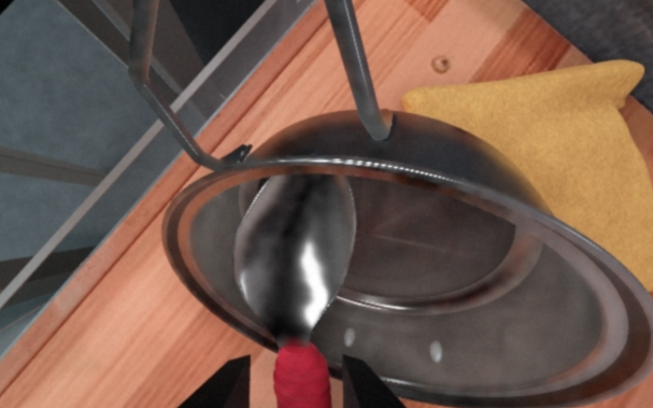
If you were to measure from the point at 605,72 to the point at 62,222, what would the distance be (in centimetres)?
110.5

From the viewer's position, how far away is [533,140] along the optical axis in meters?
0.125

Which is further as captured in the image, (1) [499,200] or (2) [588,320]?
(2) [588,320]

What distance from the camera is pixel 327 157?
0.110 ft

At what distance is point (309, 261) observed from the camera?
3.16 inches

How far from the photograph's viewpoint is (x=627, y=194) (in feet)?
0.433

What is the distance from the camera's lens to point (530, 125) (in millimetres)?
126

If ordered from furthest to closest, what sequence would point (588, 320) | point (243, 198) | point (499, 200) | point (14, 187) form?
point (14, 187)
point (243, 198)
point (588, 320)
point (499, 200)

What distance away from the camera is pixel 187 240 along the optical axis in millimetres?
65

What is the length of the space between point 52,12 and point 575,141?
128.0cm

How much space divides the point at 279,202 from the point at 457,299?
0.072 metres

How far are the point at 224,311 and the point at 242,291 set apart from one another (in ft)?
0.076

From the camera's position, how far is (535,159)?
12.5 centimetres

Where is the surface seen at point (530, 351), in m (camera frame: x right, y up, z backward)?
(0.050, -0.037, -0.072)

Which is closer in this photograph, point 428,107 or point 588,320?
point 588,320

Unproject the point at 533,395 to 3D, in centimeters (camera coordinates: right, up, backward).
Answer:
(5.0, -4.7, -7.1)

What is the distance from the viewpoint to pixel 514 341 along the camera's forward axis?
7.8 centimetres

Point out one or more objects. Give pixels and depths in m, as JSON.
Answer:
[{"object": "spoon", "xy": [292, 210], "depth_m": 0.076}, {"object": "metal pot", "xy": [436, 320], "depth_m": 0.102}]
